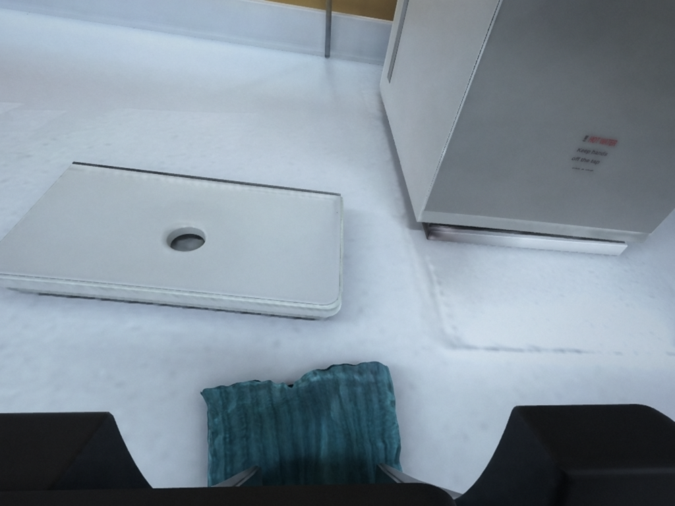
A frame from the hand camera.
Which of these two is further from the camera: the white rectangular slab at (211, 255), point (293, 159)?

Point (293, 159)

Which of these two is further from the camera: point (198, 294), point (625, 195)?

Point (625, 195)

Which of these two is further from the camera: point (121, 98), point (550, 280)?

Point (121, 98)

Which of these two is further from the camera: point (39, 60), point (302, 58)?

Point (302, 58)

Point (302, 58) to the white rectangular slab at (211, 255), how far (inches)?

15.7 inches

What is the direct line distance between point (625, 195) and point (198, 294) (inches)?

11.1 inches

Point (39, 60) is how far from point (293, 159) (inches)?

11.7 inches

